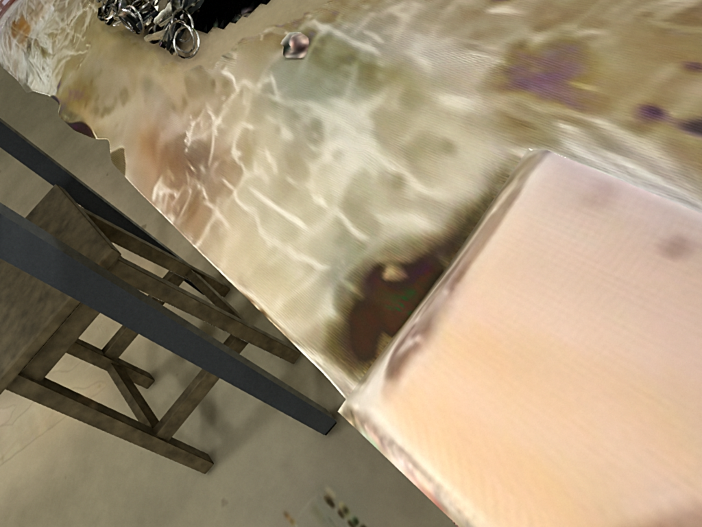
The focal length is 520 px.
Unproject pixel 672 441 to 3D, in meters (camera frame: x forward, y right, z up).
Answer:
(0.153, 0.094, -0.052)

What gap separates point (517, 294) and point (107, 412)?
1.07 meters

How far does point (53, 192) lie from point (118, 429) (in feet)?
1.69

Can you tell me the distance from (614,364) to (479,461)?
0.179 feet

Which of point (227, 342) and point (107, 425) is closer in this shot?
point (107, 425)

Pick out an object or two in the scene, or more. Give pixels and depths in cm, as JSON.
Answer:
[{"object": "wooden stool", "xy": [35, 331], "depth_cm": 88.7}]

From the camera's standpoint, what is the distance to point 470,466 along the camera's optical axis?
0.18m

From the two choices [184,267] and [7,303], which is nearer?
[7,303]

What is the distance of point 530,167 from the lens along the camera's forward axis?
22.2cm

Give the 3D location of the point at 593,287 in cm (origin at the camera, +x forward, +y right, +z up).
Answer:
(18.3, 8.5, -0.9)

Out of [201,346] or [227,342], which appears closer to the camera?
[201,346]

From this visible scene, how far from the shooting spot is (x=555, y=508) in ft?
0.53

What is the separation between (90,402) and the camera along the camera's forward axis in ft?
3.39

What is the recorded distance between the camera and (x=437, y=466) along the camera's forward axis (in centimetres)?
18.4

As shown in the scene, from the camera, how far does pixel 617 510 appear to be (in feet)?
0.50

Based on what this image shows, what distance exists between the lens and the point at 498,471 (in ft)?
0.57

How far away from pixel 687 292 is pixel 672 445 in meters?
0.05

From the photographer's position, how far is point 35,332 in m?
0.89
